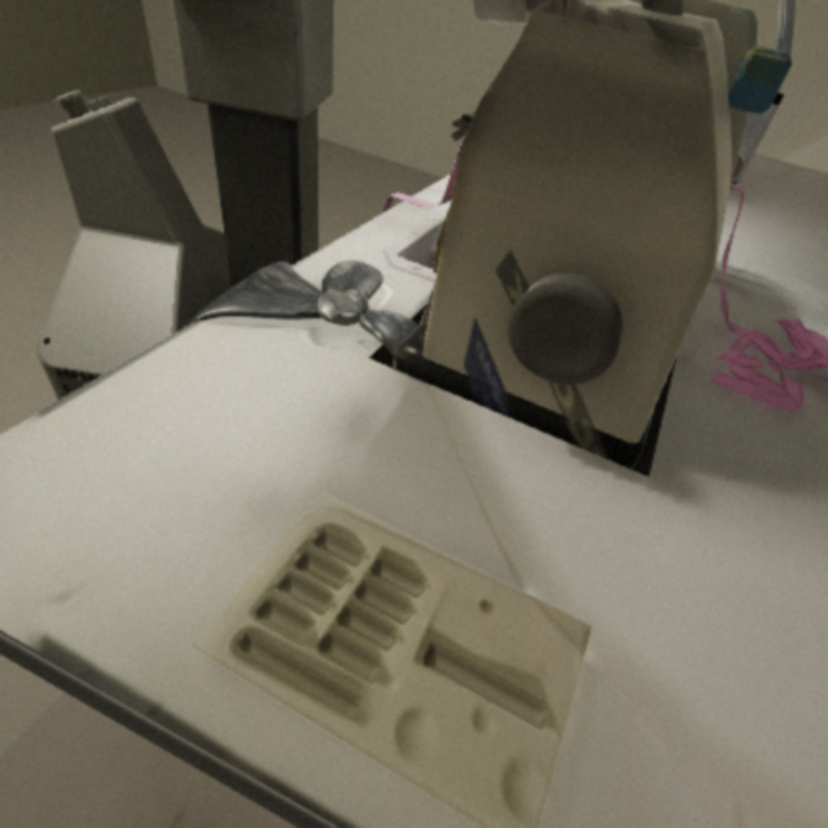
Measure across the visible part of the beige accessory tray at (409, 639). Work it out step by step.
True size ≈ 15.1 cm
Opposite edges: (264, 557), (561, 742)
Size in the image = √((561 − 264)² + (742 − 557)²) = 350 px
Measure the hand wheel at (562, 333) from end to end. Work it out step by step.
True size ≈ 6.2 cm
Opposite edges: (527, 369), (607, 289)
Size in the image = √((607 − 527)² + (369 − 289)²) = 113 px
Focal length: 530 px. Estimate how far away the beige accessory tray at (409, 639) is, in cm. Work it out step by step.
Depth = focal length × true size ÷ size in the image = 530 × 15.1 ÷ 350 = 22.9 cm
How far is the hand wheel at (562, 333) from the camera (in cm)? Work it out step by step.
Depth = focal length × true size ÷ size in the image = 530 × 6.2 ÷ 113 = 29.1 cm
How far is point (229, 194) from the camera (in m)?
0.787
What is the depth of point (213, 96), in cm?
68.2
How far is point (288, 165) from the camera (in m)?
0.752
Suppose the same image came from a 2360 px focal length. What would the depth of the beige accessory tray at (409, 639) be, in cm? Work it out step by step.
Depth = focal length × true size ÷ size in the image = 2360 × 15.1 ÷ 350 = 101.8 cm
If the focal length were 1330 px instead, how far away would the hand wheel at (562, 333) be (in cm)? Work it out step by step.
Depth = focal length × true size ÷ size in the image = 1330 × 6.2 ÷ 113 = 73.0 cm
